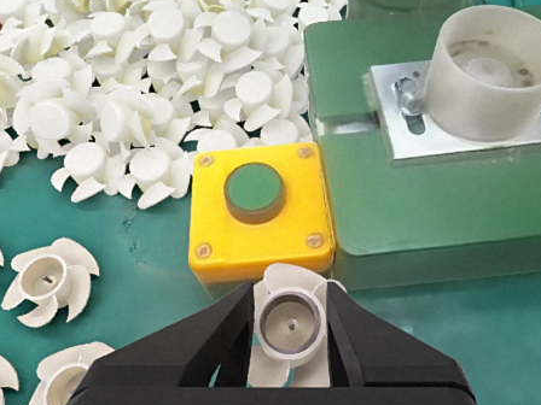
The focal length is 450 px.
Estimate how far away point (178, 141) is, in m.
0.30
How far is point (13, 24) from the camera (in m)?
0.35
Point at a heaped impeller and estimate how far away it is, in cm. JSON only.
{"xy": [99, 169], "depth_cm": 27.6}
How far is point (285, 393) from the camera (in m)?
0.08
